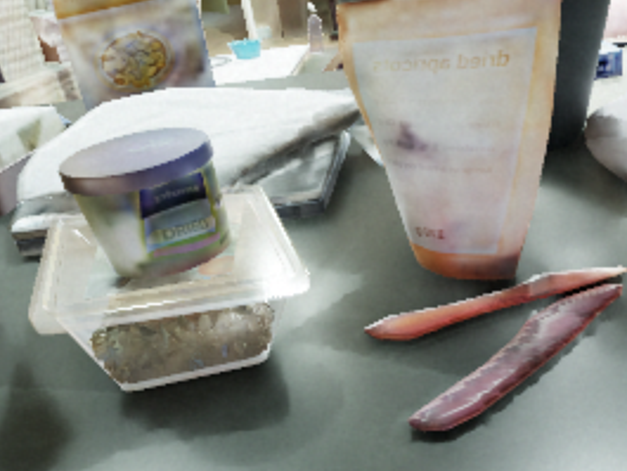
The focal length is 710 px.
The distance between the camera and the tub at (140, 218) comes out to sixteen inches.
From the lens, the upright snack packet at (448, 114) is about eighteen inches away.
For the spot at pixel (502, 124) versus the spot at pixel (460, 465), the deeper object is the spot at pixel (502, 124).
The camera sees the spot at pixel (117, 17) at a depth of thirty-nine inches.
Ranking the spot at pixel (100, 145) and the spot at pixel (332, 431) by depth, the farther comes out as the spot at pixel (100, 145).
